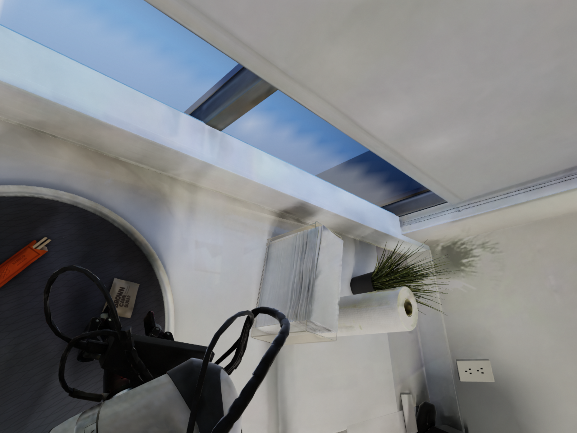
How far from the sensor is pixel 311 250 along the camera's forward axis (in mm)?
845

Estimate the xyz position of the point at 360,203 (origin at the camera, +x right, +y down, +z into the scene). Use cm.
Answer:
(24.0, -4.4, 118.5)

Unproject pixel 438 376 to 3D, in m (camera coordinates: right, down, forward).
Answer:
(0.571, 0.610, 1.349)

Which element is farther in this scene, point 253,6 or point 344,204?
point 344,204

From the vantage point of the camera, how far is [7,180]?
57.4cm

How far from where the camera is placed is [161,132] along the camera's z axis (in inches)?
27.24

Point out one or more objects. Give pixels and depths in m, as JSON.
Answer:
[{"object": "kitchen roll", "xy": [391, 318], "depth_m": 0.817}]

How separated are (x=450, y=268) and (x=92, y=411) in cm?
138.9

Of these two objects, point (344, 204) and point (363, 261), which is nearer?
point (344, 204)

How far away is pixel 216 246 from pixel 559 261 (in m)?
1.139

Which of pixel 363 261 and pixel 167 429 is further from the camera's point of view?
pixel 363 261

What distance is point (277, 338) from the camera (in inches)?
13.42

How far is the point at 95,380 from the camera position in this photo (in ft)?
1.861

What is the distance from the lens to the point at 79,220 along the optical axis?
61.6 cm

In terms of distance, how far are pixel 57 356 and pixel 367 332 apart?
65.1cm

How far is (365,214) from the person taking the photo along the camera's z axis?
1.191m

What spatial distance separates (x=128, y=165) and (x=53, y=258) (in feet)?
0.788

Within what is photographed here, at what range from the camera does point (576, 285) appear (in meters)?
1.143
